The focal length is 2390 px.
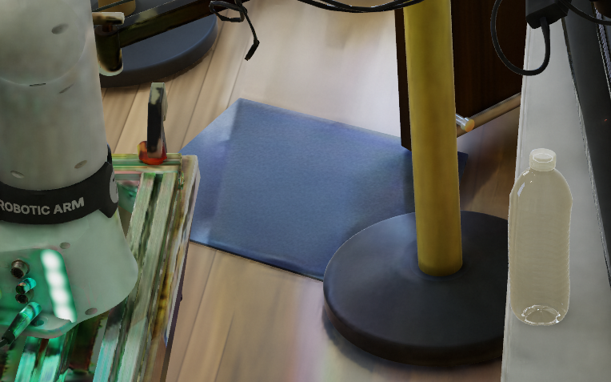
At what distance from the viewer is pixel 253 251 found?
146.50 inches

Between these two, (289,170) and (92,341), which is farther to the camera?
(289,170)

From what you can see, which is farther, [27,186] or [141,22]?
[141,22]

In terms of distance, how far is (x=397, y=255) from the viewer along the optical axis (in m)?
3.596

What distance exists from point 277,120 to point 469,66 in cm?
37.2

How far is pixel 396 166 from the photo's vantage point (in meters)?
3.892

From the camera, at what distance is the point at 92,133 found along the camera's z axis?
7.154 feet

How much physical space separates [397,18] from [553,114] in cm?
92.6

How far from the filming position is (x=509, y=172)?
3864mm

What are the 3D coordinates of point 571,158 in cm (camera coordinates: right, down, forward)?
(30.8, -3.8, 276.1)

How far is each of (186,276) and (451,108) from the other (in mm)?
549

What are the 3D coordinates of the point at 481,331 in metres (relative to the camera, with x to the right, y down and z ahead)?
(0.255, 0.204, 3.455)

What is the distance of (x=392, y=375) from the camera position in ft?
11.322

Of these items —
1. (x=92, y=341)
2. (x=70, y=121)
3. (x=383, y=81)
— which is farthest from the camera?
(x=383, y=81)

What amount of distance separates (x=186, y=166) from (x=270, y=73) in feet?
5.304

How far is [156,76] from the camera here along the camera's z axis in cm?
415.2

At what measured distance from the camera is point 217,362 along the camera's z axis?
11.494 feet
